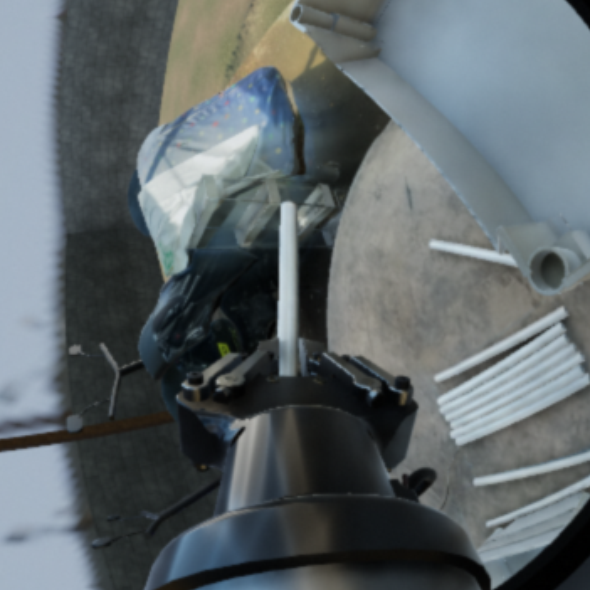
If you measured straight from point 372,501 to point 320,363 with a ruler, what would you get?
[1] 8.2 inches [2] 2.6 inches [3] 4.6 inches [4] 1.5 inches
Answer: 3
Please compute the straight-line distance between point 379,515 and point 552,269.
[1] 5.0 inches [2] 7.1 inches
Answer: 1
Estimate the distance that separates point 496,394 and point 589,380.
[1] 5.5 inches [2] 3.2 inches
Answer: 1
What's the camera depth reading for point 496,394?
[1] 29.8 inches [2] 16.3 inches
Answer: 2
